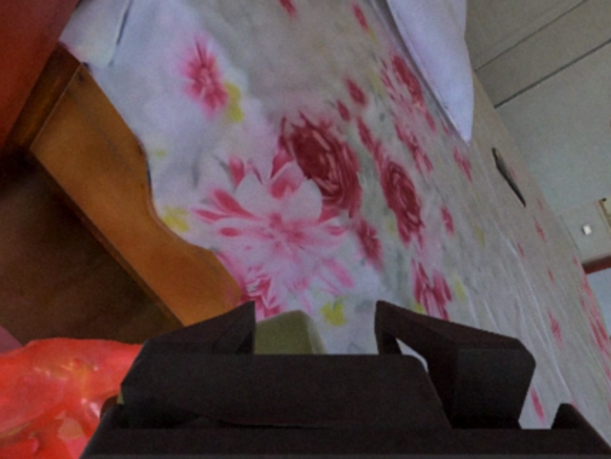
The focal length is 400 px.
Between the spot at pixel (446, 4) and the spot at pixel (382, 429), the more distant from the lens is the spot at pixel (446, 4).
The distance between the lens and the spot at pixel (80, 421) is 40 cm.
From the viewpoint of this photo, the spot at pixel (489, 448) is 7 cm away.
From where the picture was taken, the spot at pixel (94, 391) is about 40 cm away.
